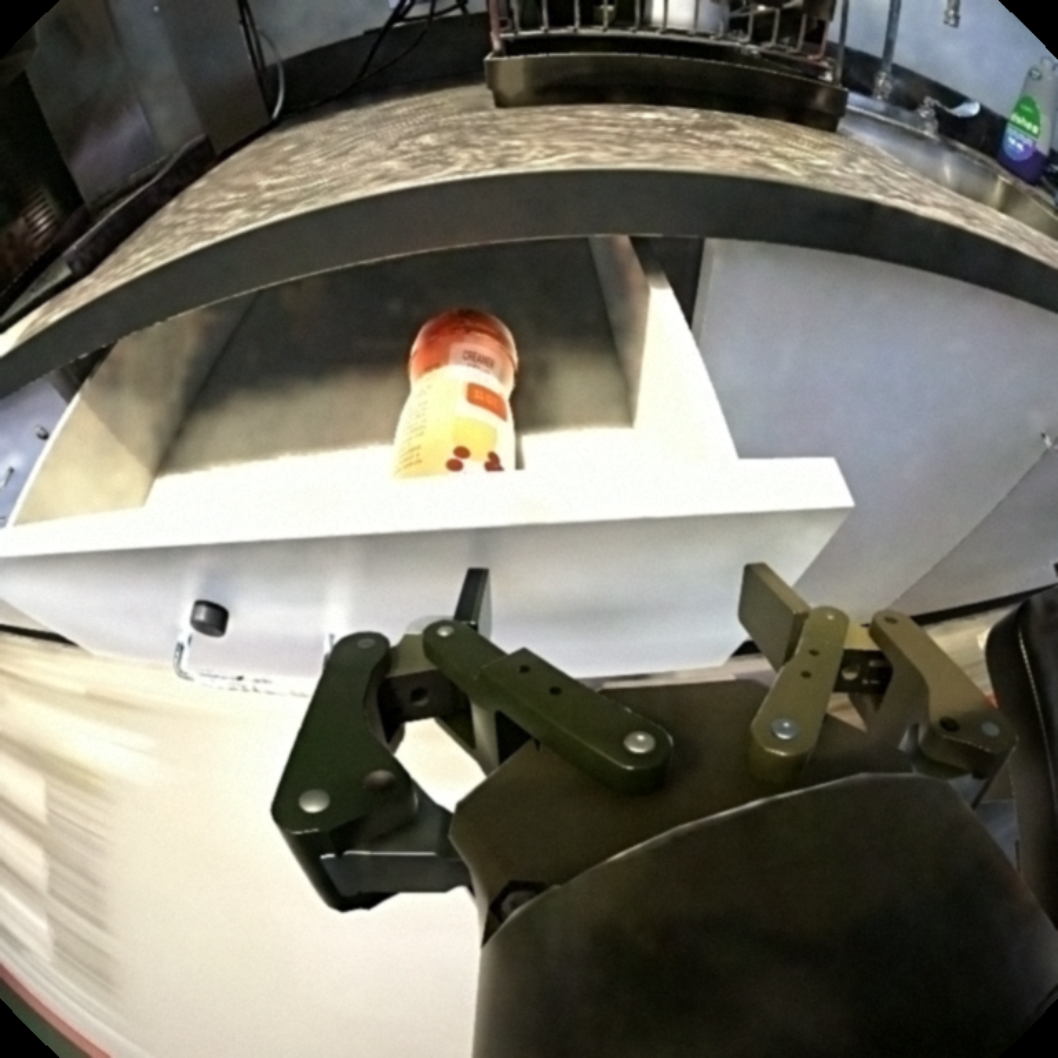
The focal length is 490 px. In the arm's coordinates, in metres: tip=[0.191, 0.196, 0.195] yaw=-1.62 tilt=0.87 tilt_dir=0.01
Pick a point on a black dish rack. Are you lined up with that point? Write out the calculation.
Black dish rack: at (726, 79)
Spot straight below the gripper: (598, 665)
Offset right in the image ≈ 0.131 m
Offset up in the image ≈ 0.336 m
Image right, in the arm's axes = (cos(yaw), sin(yaw)) = (cos(-1.62), sin(-1.62)) = (-0.049, -0.999)
Image up, in the arm's axes = (-sin(yaw), cos(yaw)) = (0.999, -0.049)
Move = offset right × image right + offset up × image up = 0.131 × (-0.049, -0.999) + 0.336 × (0.999, -0.049) = (0.329, -0.147) m
New position = tip + move = (0.191, 0.196) + (0.329, -0.147) = (0.520, 0.049) m
Length of the move = √(0.329² + (-0.147)²) = 0.360 m
Lined up (within 0.02 m)? 0.360 ≥ 0.02, so no
